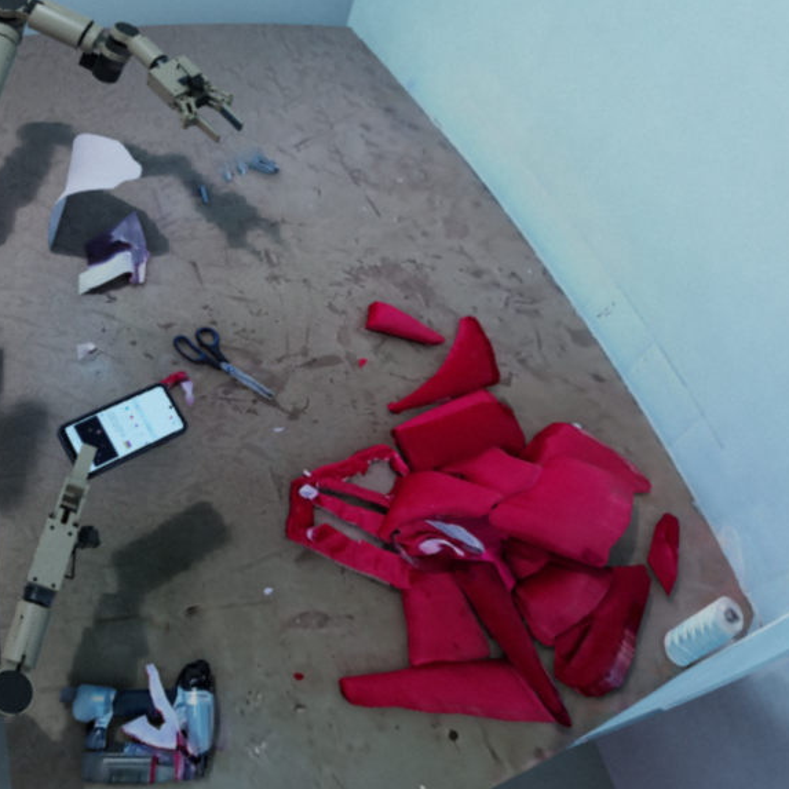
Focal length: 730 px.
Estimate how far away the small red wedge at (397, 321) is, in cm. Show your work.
Actual size: about 15.6 cm
Endpoints: (367, 314), (439, 333)
Size in pixels = sqrt((439 - 367)^2 + (333 - 314)^2) = 74 px
Distance from the camera = focal length * actual size / size in pixels = 730 * 15.6 / 74 = 153.9 cm
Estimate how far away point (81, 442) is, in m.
0.917
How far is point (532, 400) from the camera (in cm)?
146.4
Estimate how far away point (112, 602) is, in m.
1.069
